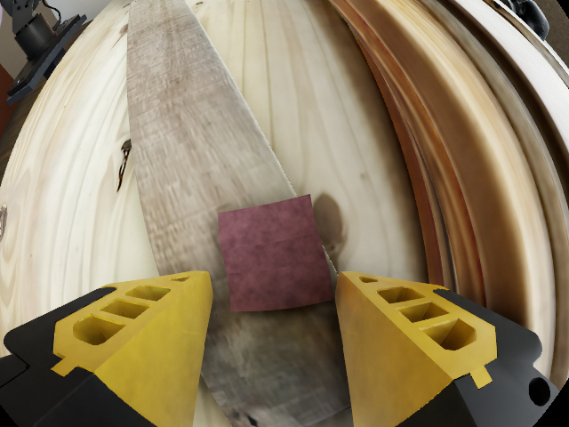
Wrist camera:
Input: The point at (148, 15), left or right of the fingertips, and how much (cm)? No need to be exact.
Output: left by 14 cm
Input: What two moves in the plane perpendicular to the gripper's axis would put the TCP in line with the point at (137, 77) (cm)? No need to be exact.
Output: left by 10 cm / up by 9 cm
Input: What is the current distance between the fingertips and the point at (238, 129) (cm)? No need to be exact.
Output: 7 cm
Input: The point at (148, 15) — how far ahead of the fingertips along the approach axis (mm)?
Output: 174 mm
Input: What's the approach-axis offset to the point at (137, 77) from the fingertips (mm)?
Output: 90 mm
